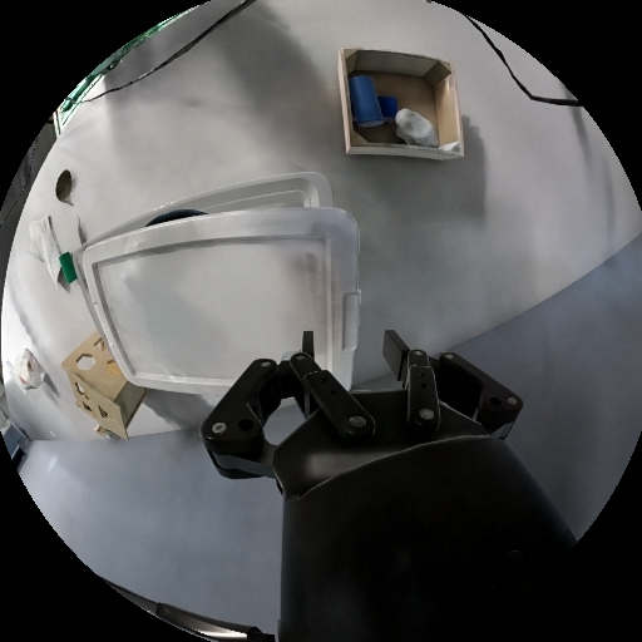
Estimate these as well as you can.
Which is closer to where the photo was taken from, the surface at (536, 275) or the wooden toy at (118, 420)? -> The wooden toy at (118, 420)
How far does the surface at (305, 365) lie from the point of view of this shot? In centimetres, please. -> Approximately 11.4 centimetres
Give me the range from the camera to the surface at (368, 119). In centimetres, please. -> Approximately 17.4 centimetres
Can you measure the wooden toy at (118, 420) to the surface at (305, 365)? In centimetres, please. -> Approximately 41.6 centimetres
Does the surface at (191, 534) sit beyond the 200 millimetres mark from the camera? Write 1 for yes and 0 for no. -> 1
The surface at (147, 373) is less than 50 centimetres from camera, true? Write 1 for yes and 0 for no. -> 1
